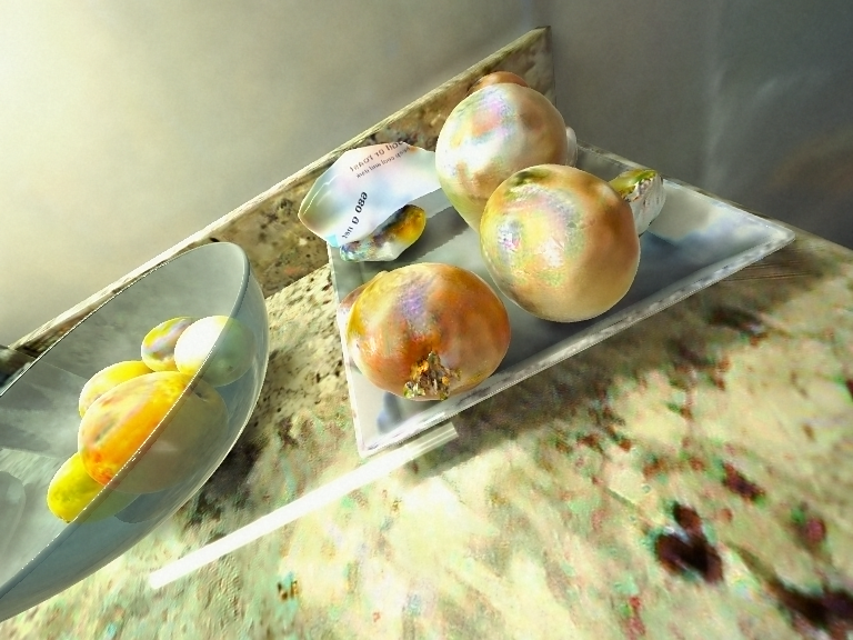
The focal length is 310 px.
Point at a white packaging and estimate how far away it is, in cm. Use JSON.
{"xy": [337, 203], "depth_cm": 26.6}
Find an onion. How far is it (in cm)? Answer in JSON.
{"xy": [542, 228], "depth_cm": 14.7}
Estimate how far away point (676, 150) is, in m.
0.469
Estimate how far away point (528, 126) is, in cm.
18.0
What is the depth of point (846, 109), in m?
0.519
